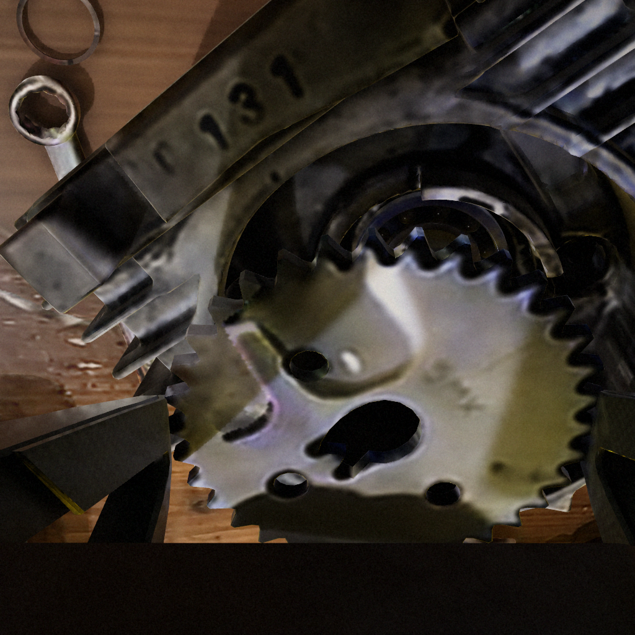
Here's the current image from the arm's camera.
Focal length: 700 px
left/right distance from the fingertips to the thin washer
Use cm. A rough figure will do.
8 cm left
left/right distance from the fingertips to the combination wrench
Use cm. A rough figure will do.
10 cm left
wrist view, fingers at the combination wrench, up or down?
up
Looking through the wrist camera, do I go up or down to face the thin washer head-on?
up
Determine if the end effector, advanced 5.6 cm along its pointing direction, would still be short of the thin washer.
yes
